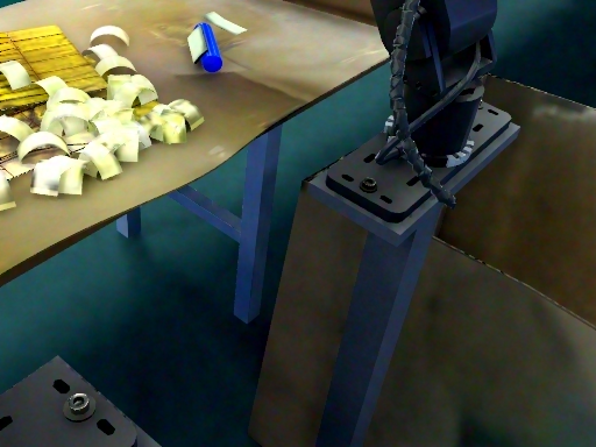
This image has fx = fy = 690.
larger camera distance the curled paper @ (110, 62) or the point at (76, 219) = curled paper @ (110, 62)
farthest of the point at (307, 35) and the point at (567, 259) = point at (567, 259)
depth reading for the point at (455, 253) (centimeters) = 82.6
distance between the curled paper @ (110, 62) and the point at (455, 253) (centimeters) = 45.4
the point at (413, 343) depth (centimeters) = 91.6
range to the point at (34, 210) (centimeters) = 47.6
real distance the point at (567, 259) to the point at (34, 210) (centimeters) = 112.9
